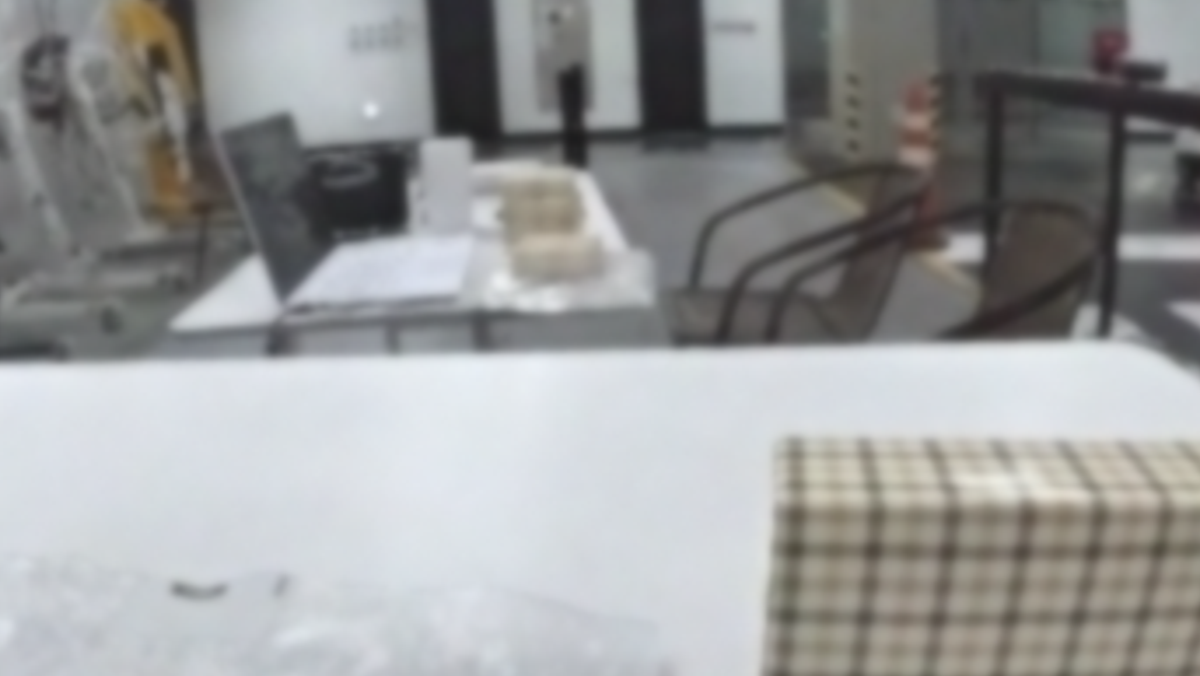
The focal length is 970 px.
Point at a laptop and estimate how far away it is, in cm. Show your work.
Location: (257, 166)
Opposite edges: (223, 166), (421, 304)
Size in the image = sqrt((421 - 223)^2 + (304 - 166)^2) = 241 px
True size ≈ 29.1 cm
Depth = focal length * true size / size in the image = 970 * 29.1 / 241 = 117.1 cm
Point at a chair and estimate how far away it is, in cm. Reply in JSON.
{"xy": [1037, 267], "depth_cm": 138.8}
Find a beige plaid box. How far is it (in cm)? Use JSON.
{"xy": [1061, 646], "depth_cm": 15.1}
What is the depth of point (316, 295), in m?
1.178
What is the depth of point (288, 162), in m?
1.342
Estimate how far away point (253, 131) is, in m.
1.221
